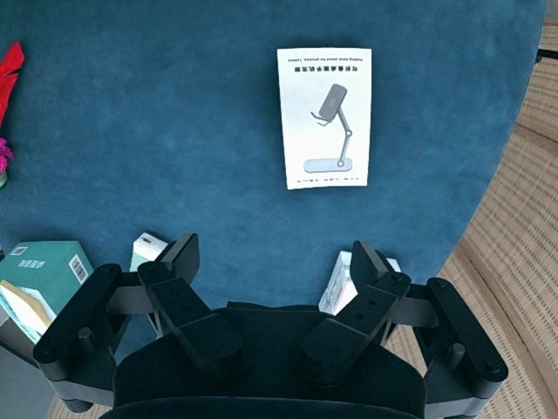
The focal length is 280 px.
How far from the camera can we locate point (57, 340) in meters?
0.055

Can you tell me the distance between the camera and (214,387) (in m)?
0.054

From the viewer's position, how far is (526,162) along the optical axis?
0.643 metres

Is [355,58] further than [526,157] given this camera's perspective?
No

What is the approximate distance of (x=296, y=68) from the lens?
0.177 metres

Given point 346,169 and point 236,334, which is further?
point 346,169

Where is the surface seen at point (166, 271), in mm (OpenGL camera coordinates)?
(-44, -24, -102)

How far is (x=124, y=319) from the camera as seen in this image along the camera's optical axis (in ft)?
0.317

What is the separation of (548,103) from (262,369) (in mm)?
1104

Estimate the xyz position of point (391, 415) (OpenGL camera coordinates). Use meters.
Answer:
(0.015, -0.028, -0.028)

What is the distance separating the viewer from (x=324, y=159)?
212 millimetres

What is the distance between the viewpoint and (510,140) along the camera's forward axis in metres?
0.728

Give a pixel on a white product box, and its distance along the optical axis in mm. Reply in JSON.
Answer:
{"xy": [327, 108], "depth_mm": 192}

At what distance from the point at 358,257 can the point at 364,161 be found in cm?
10.2

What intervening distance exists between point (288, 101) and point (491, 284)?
2.850ft

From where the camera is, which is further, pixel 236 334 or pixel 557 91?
pixel 557 91

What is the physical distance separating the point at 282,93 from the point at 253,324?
16.0cm

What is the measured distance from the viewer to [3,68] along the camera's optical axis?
164 millimetres
